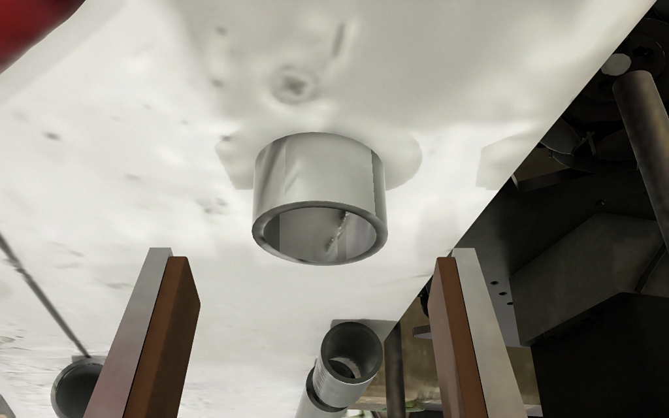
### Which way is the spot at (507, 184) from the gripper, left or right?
right

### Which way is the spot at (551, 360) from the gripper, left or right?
right

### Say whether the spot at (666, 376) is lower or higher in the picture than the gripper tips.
lower

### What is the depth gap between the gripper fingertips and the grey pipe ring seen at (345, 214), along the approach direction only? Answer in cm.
2.0cm

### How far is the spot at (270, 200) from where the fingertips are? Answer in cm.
1.8cm

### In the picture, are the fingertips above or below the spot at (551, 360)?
above

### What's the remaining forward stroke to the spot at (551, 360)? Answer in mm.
181mm

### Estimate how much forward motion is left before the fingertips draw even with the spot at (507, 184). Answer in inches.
9.0in

